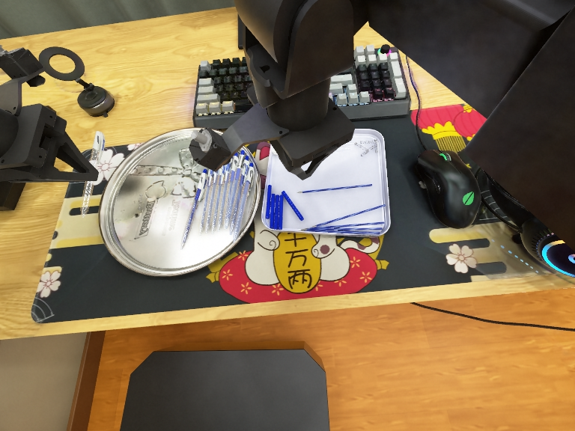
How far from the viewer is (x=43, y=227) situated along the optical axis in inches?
15.24

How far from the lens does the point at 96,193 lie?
40.1 cm

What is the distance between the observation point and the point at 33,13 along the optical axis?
0.605 m

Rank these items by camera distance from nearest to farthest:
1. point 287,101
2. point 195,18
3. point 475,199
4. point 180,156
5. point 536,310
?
point 287,101, point 475,199, point 180,156, point 195,18, point 536,310

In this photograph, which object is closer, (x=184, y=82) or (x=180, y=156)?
(x=180, y=156)

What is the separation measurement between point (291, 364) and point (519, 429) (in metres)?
0.844

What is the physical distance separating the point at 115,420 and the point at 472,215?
1341mm

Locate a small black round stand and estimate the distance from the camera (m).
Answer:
[102,99], 0.456 m

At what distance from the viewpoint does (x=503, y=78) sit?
0.299 feet

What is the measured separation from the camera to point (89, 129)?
460 mm

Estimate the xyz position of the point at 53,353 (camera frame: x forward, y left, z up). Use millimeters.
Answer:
(830, 820, -484)

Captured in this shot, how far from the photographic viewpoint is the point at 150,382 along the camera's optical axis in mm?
724

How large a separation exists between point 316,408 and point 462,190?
2.292 feet

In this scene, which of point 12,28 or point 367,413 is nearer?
point 12,28

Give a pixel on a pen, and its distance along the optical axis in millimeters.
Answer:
[227, 215], 346 millimeters

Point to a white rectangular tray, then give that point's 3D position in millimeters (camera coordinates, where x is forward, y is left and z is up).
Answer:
(369, 168), at (376, -130, 74)

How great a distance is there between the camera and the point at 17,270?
0.362m

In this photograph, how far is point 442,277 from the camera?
0.311 m

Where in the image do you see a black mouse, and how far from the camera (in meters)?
(452, 199), 0.313 meters

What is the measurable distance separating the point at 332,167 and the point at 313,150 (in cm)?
18.5

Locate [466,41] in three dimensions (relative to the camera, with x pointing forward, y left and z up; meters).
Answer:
(0.093, -0.071, 0.069)
